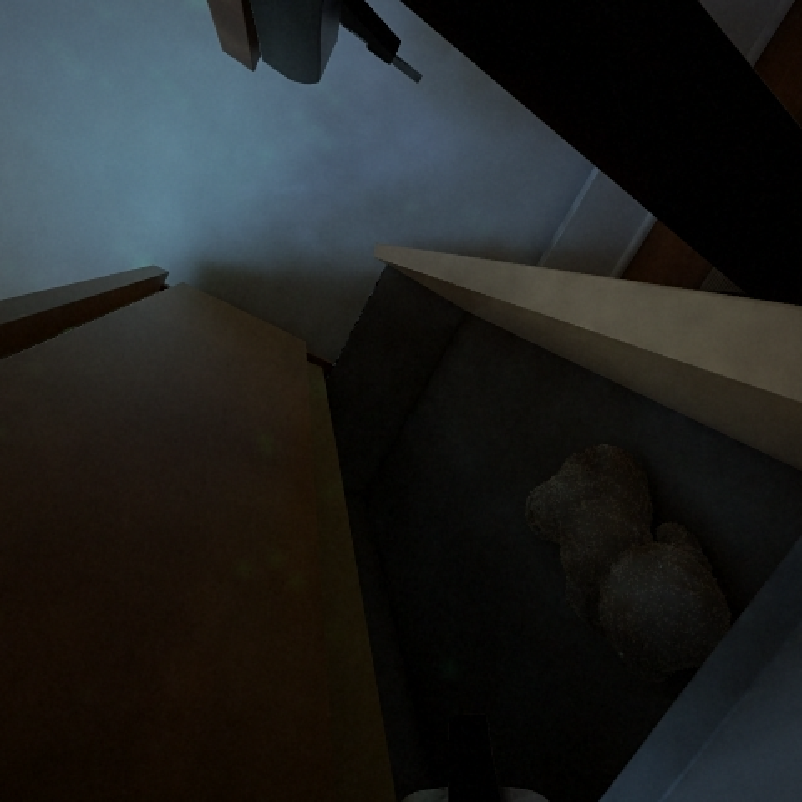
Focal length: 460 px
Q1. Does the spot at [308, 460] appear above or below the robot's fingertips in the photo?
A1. In the photo, the spot at [308, 460] is above the robot's fingertips.

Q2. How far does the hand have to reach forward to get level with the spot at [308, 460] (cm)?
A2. Around 24.2 cm to go.

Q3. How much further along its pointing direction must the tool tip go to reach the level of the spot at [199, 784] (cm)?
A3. Roughly 0.7 cm ahead of the tips.

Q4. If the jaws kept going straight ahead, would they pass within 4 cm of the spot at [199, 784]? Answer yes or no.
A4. No.

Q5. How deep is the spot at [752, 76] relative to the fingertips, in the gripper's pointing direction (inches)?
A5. 3.2 in or so.

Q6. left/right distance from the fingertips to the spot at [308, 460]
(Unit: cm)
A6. I'd say 12.1 cm to the left.

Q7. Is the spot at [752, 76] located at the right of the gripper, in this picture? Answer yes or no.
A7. Yes.

